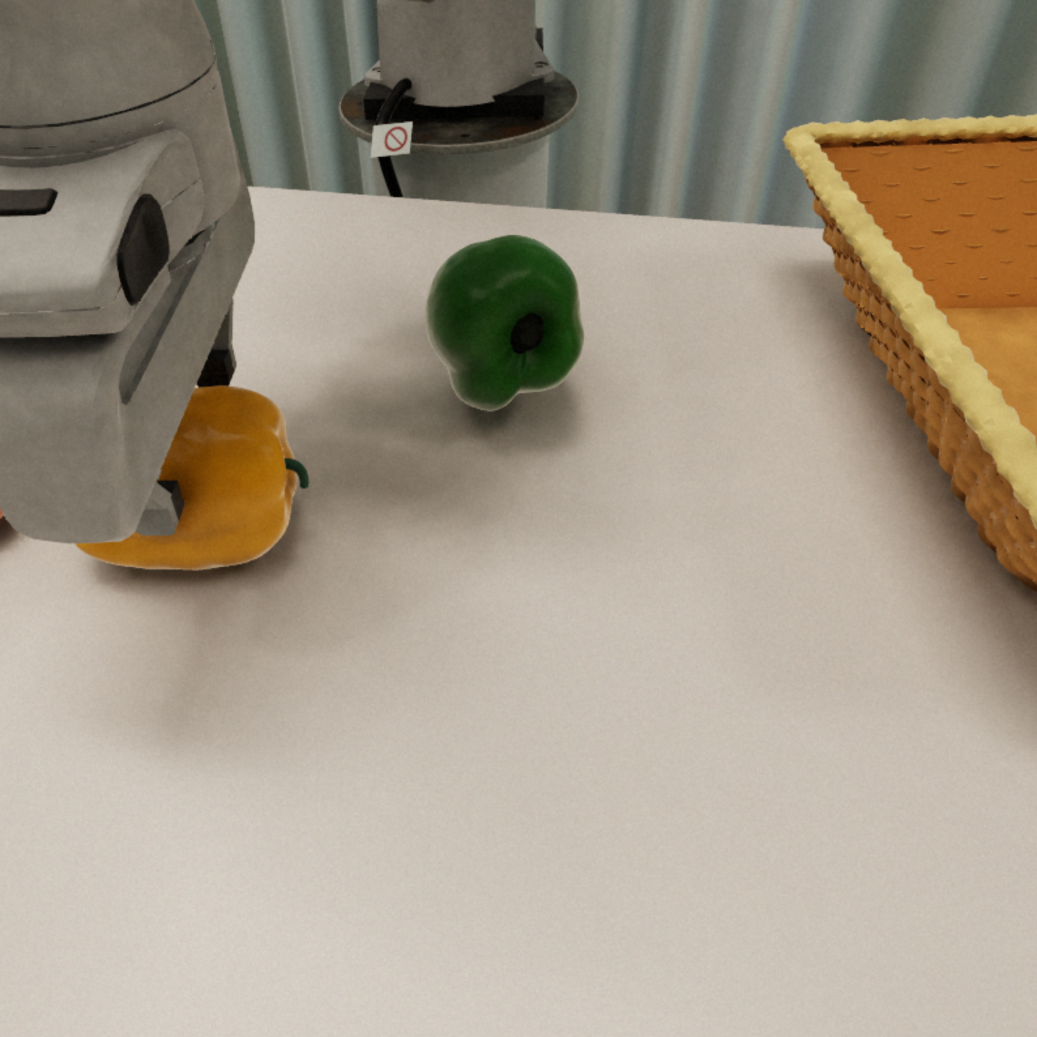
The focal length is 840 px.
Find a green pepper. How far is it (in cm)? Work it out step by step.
Position in the image: (502, 284)
Edge pixels: (475, 243), (535, 391)
Size in the image = sqrt((535 - 475)**2 + (391 - 243)**2) = 160 px
Physical size ~ 8.0 cm
Depth = focal length * physical size / size in the image = 840 * 8.0 / 160 = 42.0 cm
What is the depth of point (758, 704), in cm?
32.0
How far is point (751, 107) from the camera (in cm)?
171.3
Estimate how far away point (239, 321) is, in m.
0.547
